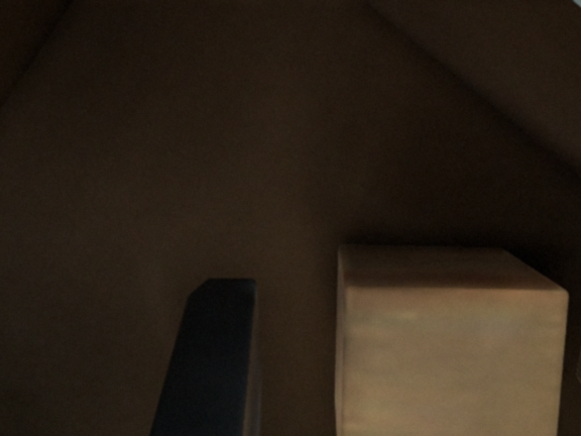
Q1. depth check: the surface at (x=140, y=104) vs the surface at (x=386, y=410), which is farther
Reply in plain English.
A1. The more distant is the surface at (x=140, y=104).

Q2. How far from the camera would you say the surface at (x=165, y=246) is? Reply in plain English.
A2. Estimated at 4.3 inches.

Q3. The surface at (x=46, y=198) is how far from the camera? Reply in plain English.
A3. Close to 4.2 inches.

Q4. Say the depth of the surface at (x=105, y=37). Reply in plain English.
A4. It's roughly 4.1 inches from the lens.

